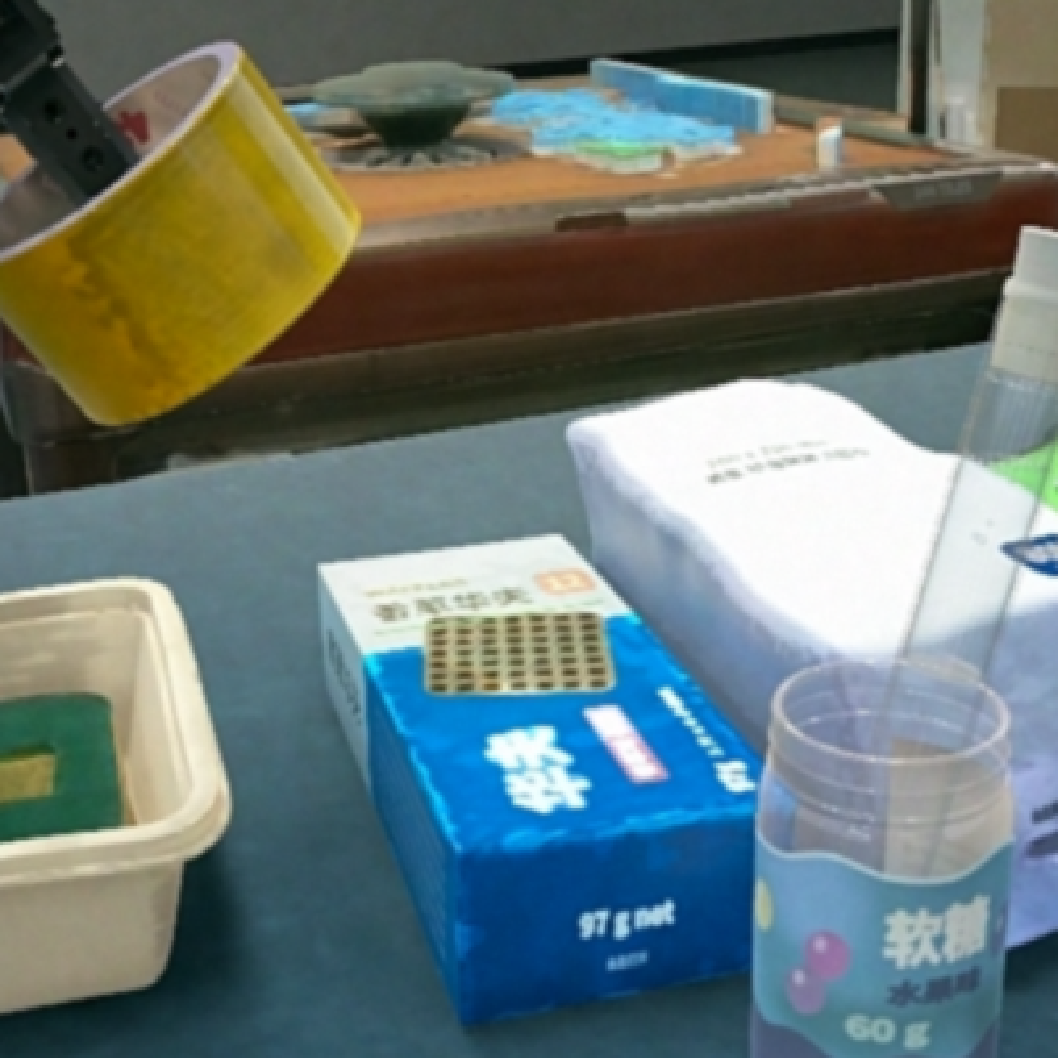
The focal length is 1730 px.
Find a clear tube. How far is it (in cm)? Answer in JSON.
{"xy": [998, 451], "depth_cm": 36.0}
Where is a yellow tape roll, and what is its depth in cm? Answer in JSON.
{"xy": [125, 280], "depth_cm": 40.5}
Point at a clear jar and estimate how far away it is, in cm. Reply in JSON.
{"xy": [893, 980], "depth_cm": 37.1}
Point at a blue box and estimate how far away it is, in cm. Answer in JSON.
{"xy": [567, 761], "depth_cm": 48.5}
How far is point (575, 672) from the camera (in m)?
0.538
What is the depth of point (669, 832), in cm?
45.8
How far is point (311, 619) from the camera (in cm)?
72.0
